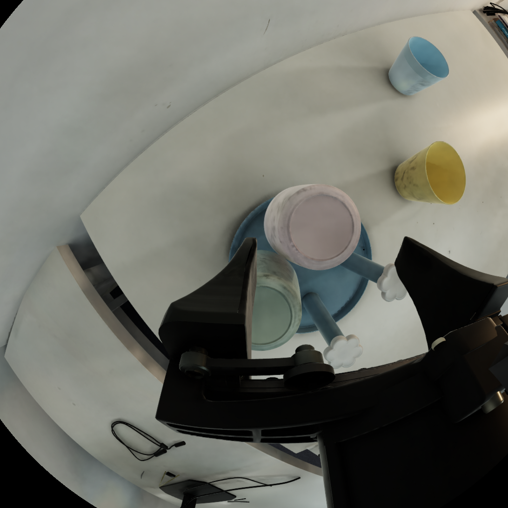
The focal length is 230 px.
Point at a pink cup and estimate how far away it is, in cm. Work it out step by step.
Location: (309, 231)
Edge pixels: (312, 184), (312, 269)
Apparent size = 269 - 184 = 85 px
Physical size ≈ 5.5 cm
Distance = focal length · physical size / apparent size = 230 · 5.5 / 85 = 14.9 cm
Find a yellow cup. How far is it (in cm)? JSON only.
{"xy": [415, 174], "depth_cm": 22.5}
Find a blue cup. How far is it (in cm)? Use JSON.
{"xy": [411, 64], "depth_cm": 21.3}
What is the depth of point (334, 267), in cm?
28.3
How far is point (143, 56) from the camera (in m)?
0.137
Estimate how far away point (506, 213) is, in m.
0.301
